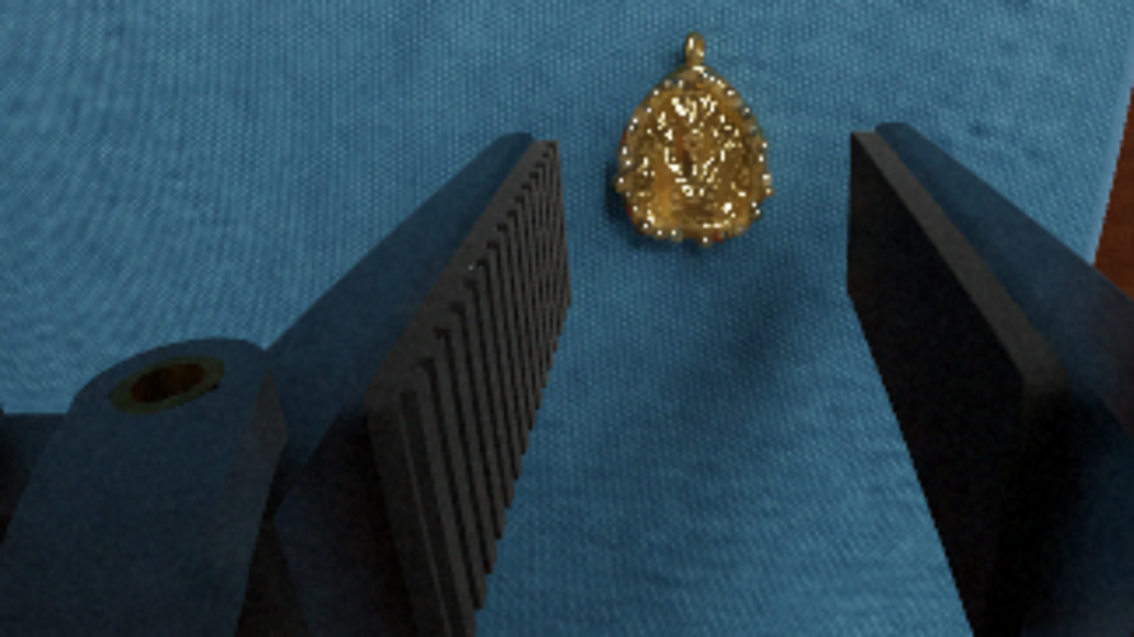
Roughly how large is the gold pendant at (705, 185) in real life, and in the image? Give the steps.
True size ≈ 2.3 cm
Opposite edges: (644, 97), (741, 237)
Apparent size = √((741 - 644)² + (237 - 97)²) = 170 px
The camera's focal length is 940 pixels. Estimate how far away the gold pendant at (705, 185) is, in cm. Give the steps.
Distance = focal length · true size / apparent size = 940 · 2.3 / 170 = 12.7 cm
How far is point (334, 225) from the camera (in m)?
0.13
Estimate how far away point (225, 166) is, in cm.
12.7
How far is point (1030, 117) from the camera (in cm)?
12.2
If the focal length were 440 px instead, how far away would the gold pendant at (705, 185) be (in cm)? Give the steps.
Distance = focal length · true size / apparent size = 440 · 2.3 / 170 = 6.0 cm
